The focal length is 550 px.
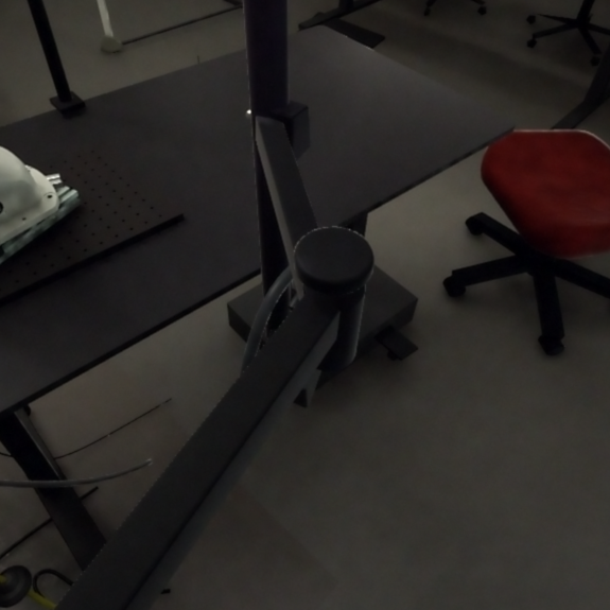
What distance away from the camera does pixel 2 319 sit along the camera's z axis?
731mm

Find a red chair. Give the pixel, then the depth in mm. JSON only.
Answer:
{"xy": [573, 233], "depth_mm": 1434}

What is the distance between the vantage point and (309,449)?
1.488 m

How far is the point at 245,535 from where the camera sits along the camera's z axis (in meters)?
1.333

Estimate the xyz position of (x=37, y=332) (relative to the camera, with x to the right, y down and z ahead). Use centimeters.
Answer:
(-35.5, 3.6, 72.0)

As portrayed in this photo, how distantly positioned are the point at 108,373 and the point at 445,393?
996 millimetres

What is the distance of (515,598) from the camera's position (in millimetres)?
1273

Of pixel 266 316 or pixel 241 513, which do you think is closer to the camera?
pixel 266 316

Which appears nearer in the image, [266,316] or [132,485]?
[266,316]

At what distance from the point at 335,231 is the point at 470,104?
1054 mm

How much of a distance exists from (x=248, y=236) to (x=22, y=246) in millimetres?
333

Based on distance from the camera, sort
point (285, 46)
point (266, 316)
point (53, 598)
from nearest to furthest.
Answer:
point (285, 46)
point (266, 316)
point (53, 598)

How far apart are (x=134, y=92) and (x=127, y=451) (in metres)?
0.903

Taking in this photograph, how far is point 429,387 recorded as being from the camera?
1.635 m

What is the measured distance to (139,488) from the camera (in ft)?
4.575

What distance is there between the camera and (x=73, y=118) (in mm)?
1068

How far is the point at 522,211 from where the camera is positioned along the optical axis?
154.1cm

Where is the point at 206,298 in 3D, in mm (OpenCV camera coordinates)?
(-141, -9, 777)
